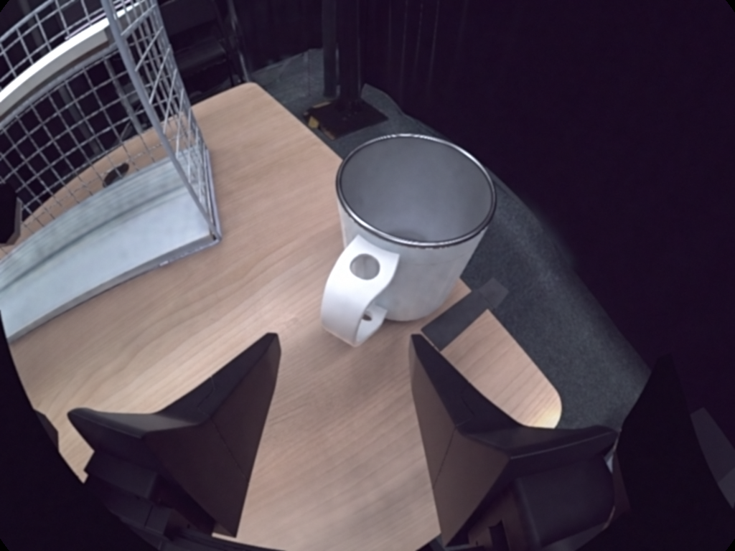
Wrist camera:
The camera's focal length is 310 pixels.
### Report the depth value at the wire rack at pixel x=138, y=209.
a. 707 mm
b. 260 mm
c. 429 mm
b.

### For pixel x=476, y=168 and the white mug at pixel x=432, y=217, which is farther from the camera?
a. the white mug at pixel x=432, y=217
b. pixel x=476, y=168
a.

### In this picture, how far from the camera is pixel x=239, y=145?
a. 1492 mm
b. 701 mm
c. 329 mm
c.

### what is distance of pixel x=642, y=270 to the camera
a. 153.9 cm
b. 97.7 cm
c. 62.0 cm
c.

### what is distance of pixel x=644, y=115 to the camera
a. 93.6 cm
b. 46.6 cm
b.

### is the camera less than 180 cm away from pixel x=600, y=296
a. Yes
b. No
a.

